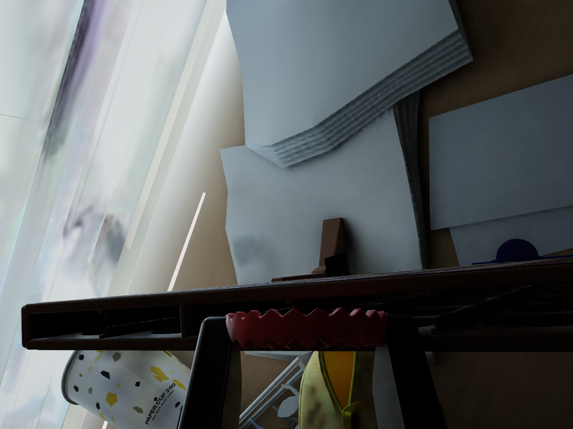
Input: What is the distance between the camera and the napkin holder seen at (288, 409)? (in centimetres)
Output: Close to 37.3 cm.
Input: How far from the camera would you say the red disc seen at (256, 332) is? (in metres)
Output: Roughly 0.094 m.
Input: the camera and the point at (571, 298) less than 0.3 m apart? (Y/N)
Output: Y.
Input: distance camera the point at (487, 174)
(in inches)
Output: Maybe 13.3 in.
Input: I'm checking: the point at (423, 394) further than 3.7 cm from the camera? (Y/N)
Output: Y.
